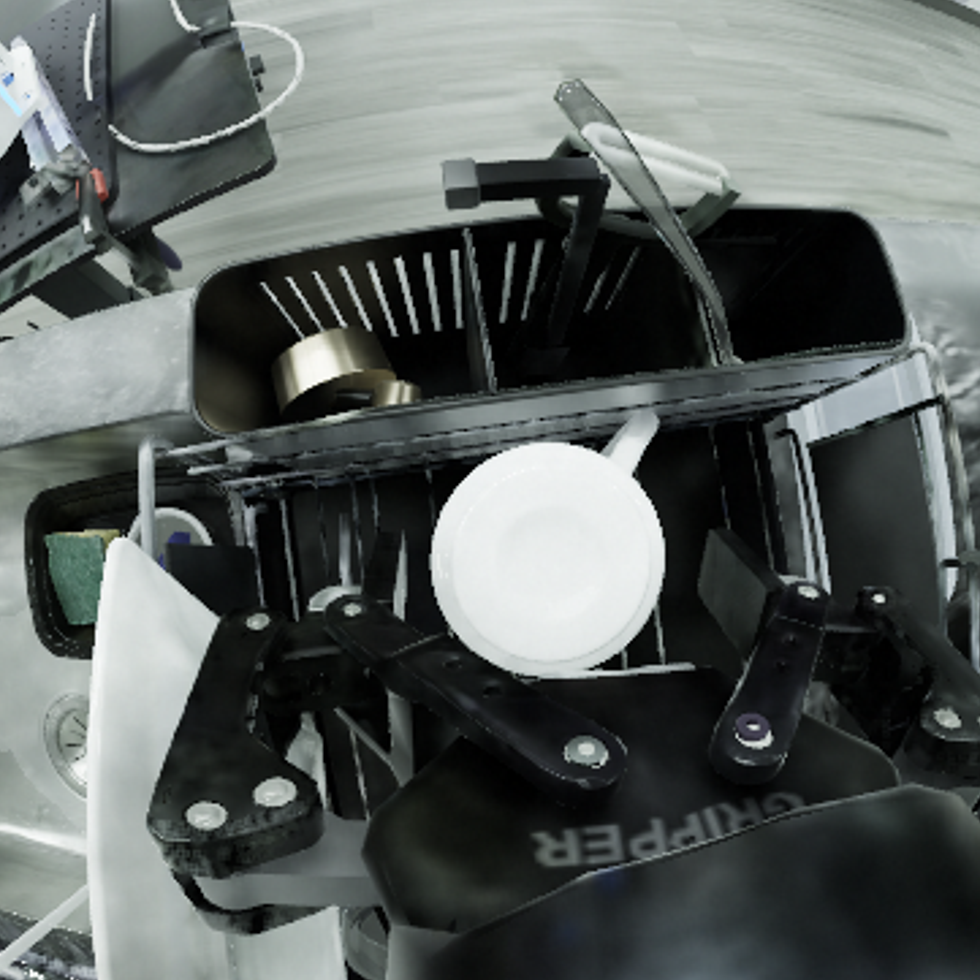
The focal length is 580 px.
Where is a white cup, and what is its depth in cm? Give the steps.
Position in the image: (541, 557)
Opposite edges: (432, 550), (662, 539)
Size in the image = √((662 − 432)² + (550 − 539)²) = 230 px
Physical size ≈ 6.4 cm
Depth = focal length × physical size / size in the image = 580 × 6.4 / 230 = 16.1 cm
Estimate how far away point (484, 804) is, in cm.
6.6
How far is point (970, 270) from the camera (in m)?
0.34
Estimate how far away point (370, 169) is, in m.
1.36
